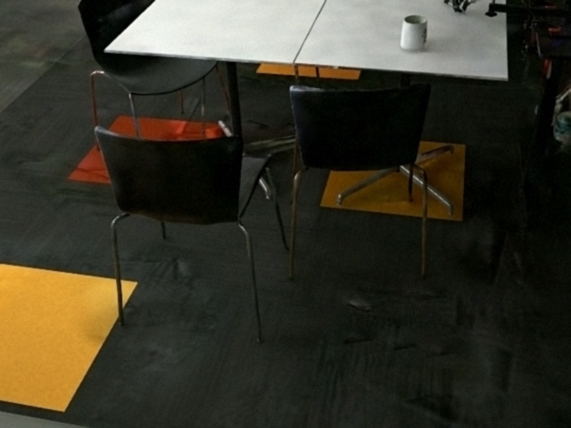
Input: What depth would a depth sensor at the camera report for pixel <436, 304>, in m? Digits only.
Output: 2.52
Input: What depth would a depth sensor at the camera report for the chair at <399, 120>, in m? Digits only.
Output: 2.27
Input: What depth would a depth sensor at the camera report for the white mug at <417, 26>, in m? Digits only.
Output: 2.49
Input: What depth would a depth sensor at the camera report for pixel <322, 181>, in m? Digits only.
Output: 3.17
